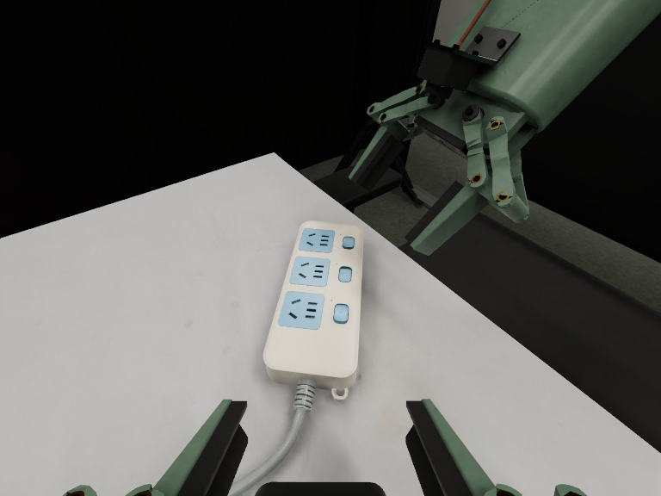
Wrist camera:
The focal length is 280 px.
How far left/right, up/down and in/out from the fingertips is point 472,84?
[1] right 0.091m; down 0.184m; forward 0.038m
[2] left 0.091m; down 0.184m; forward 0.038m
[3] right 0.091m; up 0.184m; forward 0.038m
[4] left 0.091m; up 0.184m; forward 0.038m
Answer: [3]
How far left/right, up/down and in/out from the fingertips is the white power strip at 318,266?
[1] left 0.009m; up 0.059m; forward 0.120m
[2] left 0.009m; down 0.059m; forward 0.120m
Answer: [1]
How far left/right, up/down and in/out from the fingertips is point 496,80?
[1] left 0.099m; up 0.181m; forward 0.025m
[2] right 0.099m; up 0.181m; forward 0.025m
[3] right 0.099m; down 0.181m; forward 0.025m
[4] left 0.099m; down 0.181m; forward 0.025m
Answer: [2]
